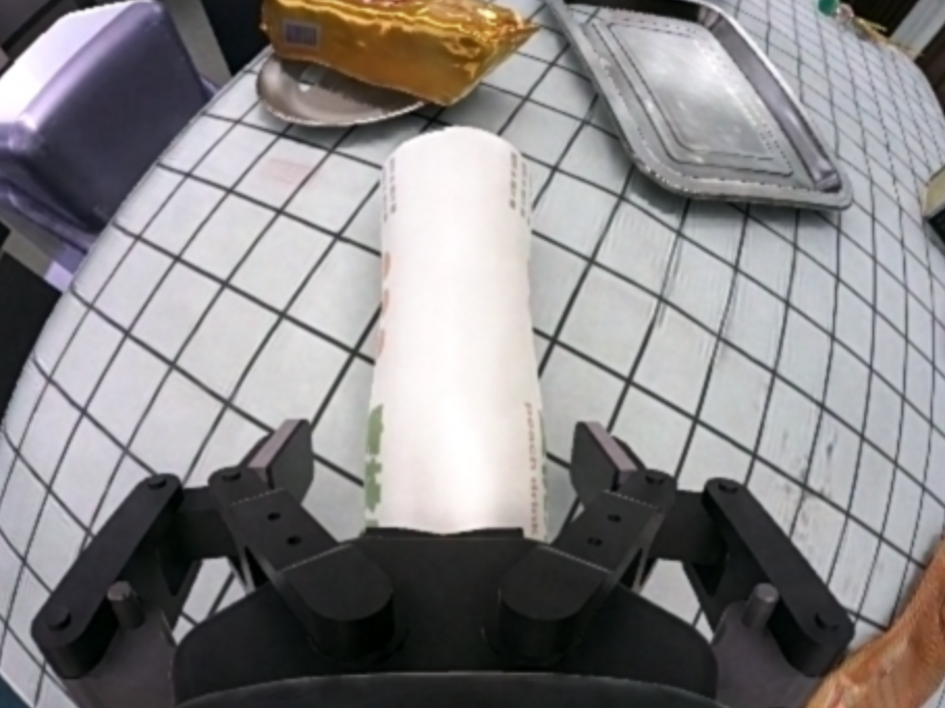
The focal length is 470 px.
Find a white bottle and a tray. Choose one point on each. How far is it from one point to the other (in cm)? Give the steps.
White bottle: pixel (457, 187), depth ≈ 14.7 cm
Tray: pixel (692, 67), depth ≈ 25.3 cm
Gap in the image plane ≈ 24.6 cm
Depth gap = 25.3 - 14.7 = 10.6 cm
Total distance = sqrt(gap in the image plane^2 + depth gap^2) = sqrt(24.6^2 + 10.6^2) = 26.8 cm
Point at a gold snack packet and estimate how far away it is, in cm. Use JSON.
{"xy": [347, 9], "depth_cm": 17.9}
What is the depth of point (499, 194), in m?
0.151
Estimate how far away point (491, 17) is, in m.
0.175
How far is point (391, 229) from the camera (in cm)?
15.6
